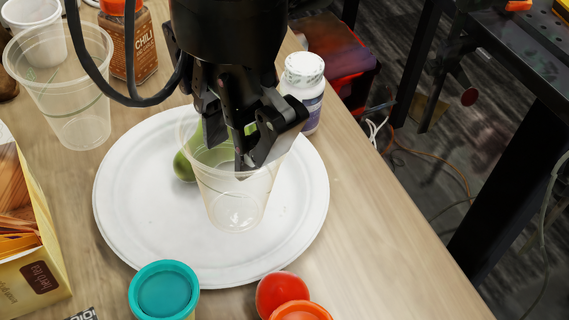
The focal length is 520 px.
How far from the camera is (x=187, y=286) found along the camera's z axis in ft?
1.269

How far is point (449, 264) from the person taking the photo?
18.58 inches

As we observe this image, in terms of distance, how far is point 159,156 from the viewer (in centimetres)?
53.0

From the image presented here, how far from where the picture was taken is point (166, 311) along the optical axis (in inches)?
14.66

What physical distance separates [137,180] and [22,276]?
15.1 cm

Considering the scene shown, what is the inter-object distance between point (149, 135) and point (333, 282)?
0.773ft

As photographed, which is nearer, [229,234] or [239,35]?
[239,35]

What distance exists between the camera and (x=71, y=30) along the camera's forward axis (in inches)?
9.17

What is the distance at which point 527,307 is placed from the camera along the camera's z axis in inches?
63.89

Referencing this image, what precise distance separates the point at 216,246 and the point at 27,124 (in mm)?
253

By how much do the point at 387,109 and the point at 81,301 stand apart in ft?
6.159

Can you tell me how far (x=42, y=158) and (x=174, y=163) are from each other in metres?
0.143

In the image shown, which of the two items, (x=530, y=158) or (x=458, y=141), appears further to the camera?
(x=458, y=141)

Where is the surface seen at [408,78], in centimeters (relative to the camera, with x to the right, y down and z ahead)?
(45.4, -29.8, 189.8)

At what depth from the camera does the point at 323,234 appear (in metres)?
0.483

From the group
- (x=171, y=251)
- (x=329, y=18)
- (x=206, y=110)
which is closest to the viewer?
(x=206, y=110)

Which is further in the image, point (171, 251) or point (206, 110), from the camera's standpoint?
point (171, 251)

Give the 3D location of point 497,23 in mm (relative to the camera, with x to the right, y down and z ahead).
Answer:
(264, -169, 645)

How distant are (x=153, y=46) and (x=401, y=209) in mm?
329

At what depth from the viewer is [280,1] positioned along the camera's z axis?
300 millimetres

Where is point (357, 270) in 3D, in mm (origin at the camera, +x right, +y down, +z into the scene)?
(65, 98, 462)

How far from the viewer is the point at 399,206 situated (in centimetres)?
51.1

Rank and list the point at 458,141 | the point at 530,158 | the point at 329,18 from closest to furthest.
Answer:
the point at 530,158 → the point at 329,18 → the point at 458,141
